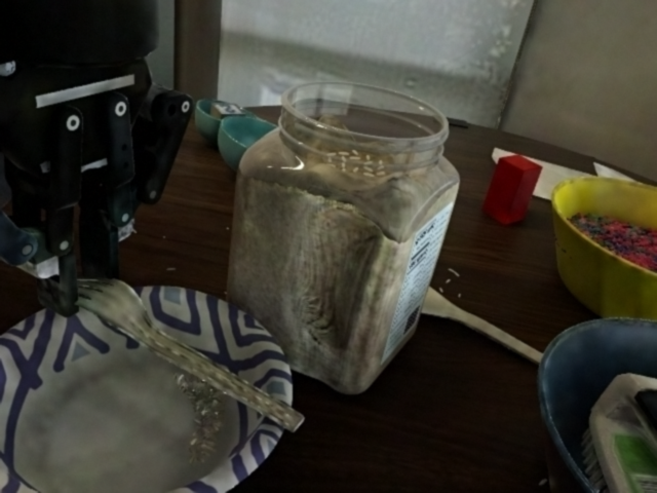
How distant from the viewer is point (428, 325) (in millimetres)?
405

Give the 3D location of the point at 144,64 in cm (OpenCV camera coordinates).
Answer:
(-8.3, -8.2, 26.3)

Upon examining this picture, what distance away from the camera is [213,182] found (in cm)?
53.5

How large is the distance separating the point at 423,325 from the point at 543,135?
5.552 feet

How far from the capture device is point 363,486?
0.939 ft

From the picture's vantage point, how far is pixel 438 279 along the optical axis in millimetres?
456

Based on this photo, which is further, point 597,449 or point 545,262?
point 545,262

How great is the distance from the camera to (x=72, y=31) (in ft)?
0.664

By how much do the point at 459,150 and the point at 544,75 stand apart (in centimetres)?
129.4

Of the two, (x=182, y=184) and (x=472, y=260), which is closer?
(x=472, y=260)

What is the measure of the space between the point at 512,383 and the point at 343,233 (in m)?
0.162

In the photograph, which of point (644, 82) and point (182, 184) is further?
point (644, 82)

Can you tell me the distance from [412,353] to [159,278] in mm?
177

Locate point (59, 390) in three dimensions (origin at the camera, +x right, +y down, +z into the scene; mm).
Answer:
(-138, 74, 301)

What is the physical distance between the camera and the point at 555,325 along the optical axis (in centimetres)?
43.0

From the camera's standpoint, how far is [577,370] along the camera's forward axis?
32.1cm

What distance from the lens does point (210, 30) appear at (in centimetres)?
196.2
